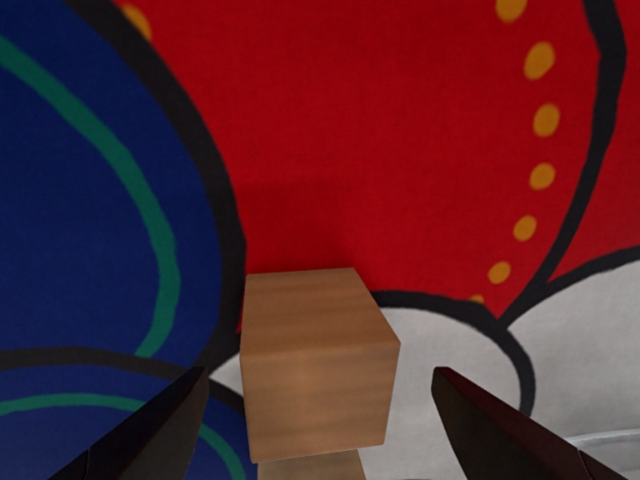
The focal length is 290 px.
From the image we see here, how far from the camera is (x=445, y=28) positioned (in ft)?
0.347

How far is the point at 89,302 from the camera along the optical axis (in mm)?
118

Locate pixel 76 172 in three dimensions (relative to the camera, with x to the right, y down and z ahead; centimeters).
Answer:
(-8.9, -2.5, 9.7)

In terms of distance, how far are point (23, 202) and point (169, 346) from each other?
8.3cm

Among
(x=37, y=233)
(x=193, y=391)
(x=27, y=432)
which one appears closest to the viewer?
(x=193, y=391)

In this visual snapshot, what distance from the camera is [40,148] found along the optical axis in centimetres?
9.2

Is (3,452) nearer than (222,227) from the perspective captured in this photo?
No

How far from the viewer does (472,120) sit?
0.121 metres

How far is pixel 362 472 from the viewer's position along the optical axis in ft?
0.450

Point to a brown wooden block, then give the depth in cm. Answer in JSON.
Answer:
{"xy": [299, 385], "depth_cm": 9.0}

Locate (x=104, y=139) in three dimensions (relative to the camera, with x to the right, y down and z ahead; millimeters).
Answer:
(-77, -36, 95)

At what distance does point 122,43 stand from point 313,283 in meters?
0.106

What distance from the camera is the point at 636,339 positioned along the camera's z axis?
19.7 centimetres

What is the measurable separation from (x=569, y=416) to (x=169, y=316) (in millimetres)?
275

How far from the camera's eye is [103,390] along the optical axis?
13.7 cm

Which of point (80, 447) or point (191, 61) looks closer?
point (191, 61)

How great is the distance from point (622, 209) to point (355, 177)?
138 millimetres

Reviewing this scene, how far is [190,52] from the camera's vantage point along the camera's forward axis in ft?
0.299
